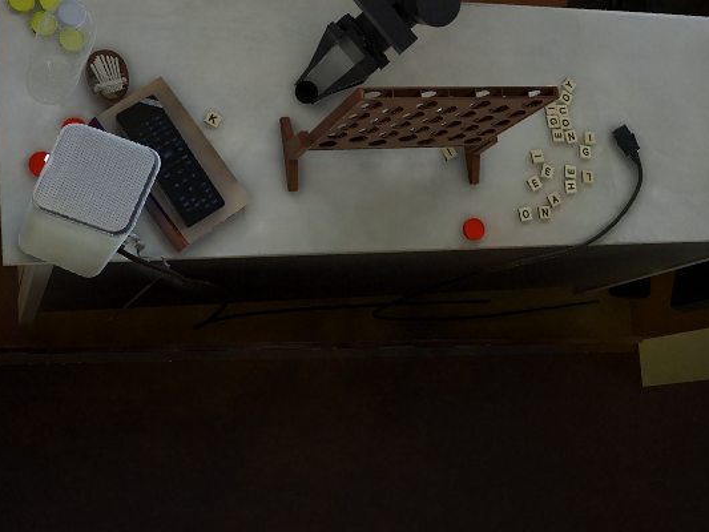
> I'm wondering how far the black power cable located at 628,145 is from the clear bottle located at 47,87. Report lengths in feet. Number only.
2.7
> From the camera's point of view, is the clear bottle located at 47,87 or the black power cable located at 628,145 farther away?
black power cable
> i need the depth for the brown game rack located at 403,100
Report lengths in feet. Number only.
3.6
